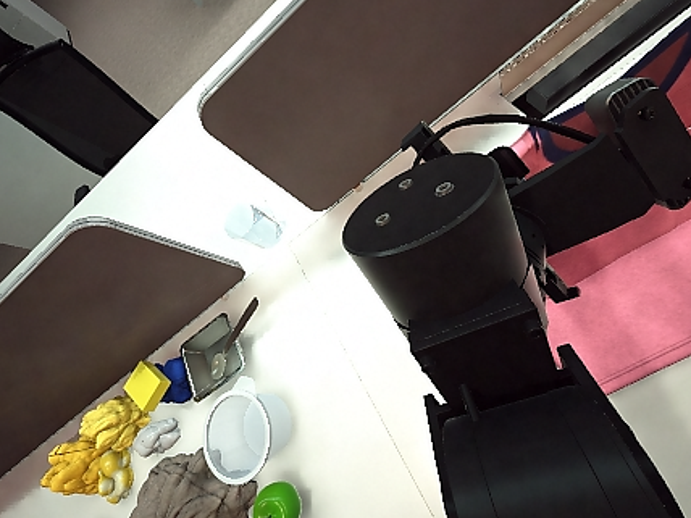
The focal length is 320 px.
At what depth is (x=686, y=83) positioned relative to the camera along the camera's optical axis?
290 millimetres

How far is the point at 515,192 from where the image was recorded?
17.5 centimetres

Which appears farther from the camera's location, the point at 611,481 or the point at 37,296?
the point at 37,296

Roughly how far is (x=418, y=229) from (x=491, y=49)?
609 millimetres

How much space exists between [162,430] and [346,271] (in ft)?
1.764

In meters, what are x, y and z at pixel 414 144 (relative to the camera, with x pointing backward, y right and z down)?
(-0.196, 0.044, -0.071)

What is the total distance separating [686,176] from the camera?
0.482ft

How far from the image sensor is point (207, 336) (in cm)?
71.7

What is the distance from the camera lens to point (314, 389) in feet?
1.968

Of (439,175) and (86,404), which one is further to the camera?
(86,404)

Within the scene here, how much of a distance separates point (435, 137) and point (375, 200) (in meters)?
0.078

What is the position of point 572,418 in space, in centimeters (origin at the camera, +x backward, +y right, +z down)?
(-8.8, 6.7, 4.7)

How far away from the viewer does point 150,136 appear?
1073 millimetres

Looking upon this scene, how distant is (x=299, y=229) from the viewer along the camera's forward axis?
71.3 cm

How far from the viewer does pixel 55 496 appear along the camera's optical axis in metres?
0.832

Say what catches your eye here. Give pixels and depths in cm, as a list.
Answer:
- grey tray (205, 341): 72.4 cm
- chair (44, 92): 125.4 cm
- clear cup (255, 220): 63.1 cm

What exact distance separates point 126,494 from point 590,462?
982 mm
